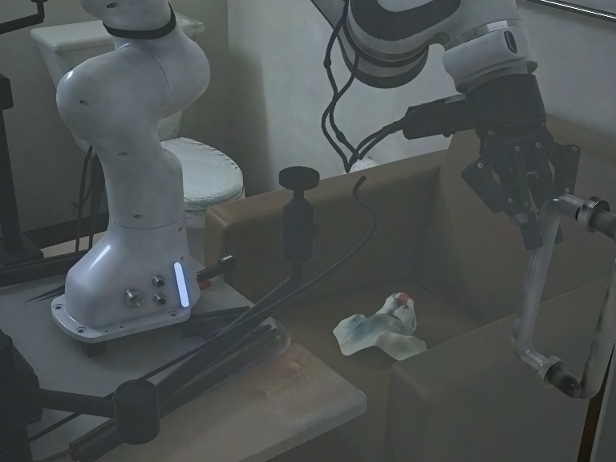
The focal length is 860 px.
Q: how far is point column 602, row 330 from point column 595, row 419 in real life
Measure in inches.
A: 31.6
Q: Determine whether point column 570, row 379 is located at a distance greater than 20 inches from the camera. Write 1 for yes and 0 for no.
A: 1
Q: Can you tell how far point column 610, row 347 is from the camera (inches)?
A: 33.1
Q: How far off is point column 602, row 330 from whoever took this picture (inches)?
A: 32.8
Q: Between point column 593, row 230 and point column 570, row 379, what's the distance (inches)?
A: 6.8
